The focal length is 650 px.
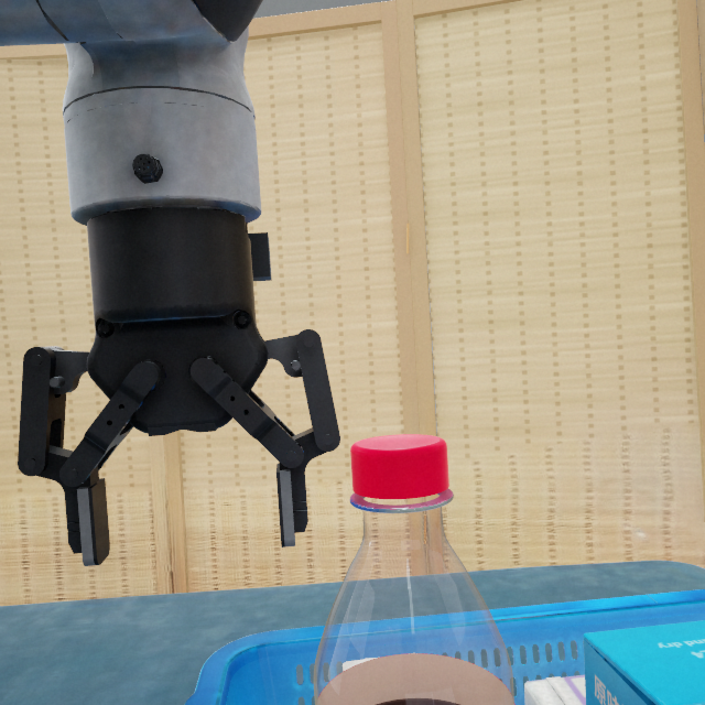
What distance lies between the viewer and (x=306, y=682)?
370 mm

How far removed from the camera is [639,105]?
1143mm

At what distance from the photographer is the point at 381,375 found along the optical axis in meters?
1.254

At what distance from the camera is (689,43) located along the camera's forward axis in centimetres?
110.9

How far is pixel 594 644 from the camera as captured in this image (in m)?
0.228

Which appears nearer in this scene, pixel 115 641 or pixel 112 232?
pixel 112 232

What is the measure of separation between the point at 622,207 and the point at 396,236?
40.6 centimetres

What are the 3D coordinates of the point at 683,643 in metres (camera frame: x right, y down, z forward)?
(0.113, 0.099, 0.223)

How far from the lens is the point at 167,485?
1304mm

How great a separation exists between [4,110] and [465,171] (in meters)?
0.909

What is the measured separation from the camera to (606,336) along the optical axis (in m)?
1.175

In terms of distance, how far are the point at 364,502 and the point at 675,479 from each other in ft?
3.713

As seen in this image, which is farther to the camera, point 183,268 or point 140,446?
point 140,446

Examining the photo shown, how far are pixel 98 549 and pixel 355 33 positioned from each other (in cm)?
117.0

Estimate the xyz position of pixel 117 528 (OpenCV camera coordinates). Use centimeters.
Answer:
(-47.7, 35.7, 132.4)

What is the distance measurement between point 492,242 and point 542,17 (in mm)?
408

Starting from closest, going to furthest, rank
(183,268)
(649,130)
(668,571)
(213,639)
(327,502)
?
1. (183,268)
2. (213,639)
3. (668,571)
4. (649,130)
5. (327,502)

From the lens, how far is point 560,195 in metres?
1.176

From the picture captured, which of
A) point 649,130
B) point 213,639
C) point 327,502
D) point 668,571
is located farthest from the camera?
point 327,502

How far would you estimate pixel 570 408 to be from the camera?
3.908 ft

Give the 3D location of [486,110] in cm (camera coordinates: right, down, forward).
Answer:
(24.5, -44.4, 119.7)

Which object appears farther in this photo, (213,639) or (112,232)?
(213,639)

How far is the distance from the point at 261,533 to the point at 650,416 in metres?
0.766
